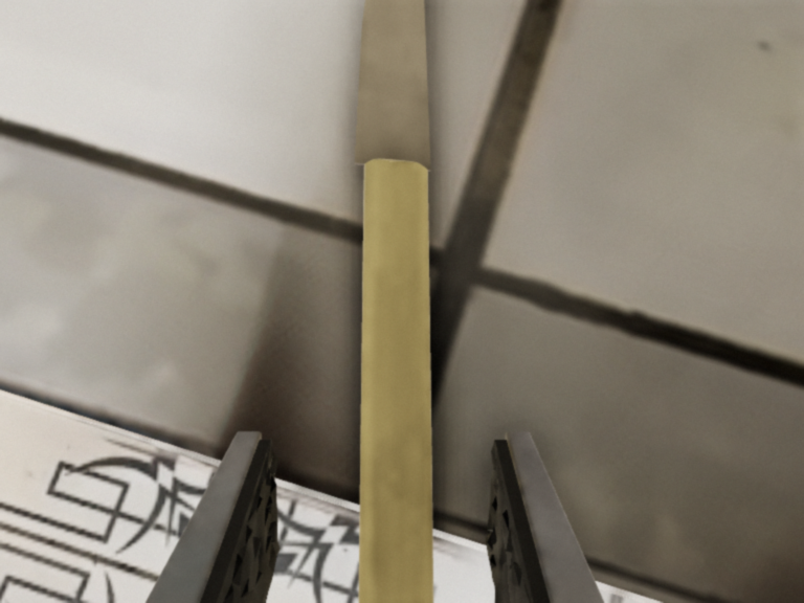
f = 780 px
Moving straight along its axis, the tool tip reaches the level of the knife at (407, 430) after 13 mm.
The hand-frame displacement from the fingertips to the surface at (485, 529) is 19 mm right, 14 mm down and 11 mm forward.
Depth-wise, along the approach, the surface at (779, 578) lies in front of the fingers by 6 mm.
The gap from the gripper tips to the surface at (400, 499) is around 8 mm.
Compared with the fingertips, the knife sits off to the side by 4 mm right.
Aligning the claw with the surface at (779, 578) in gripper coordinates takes 74 mm right and 21 mm down.
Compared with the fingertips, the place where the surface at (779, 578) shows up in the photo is lower.
